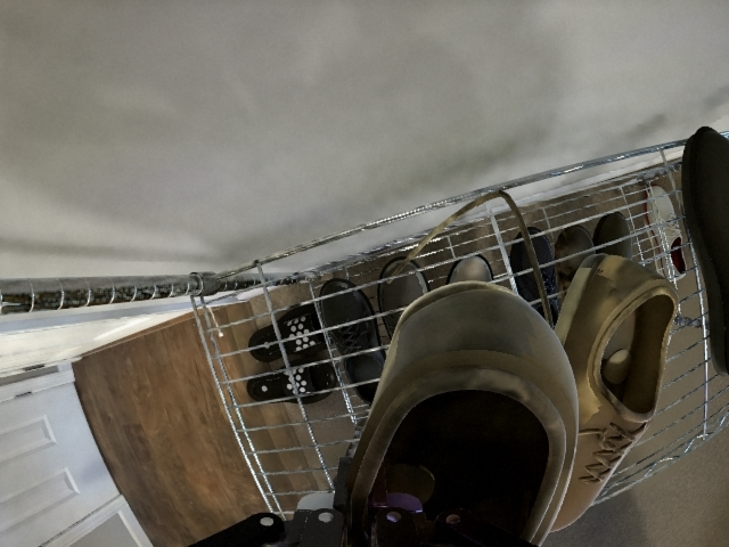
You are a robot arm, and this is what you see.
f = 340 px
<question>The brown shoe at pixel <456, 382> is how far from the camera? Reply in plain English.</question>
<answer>Depth: 8.0 cm.</answer>
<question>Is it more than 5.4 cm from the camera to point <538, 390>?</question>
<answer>yes</answer>
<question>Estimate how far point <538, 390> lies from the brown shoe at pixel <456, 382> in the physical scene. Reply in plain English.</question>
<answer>approx 2.4 cm</answer>
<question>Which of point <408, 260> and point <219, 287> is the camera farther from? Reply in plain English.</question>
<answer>Point <219, 287>.</answer>
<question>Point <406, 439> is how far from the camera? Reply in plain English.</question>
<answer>That's 14.8 cm.</answer>
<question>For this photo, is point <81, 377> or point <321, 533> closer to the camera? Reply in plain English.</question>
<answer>Looks like point <321, 533>.</answer>
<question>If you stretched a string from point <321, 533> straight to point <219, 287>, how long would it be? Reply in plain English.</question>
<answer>The distance is about 33.4 cm.</answer>
